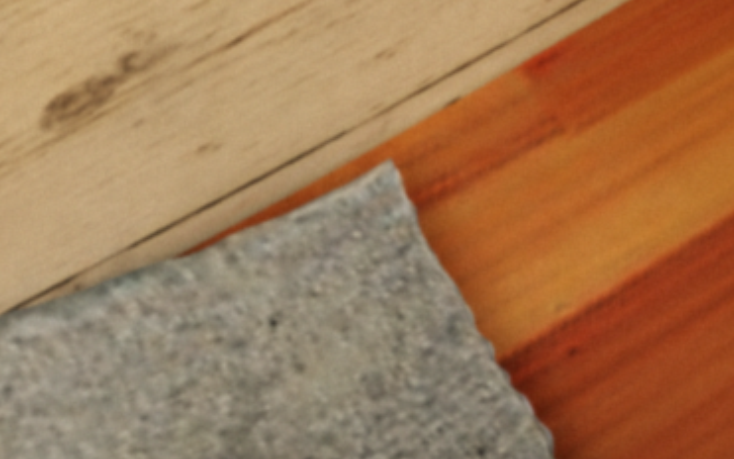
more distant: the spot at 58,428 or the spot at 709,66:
the spot at 709,66
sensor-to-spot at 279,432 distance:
13.2 inches
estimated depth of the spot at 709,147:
15.0 inches
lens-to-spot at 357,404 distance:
13.3 inches
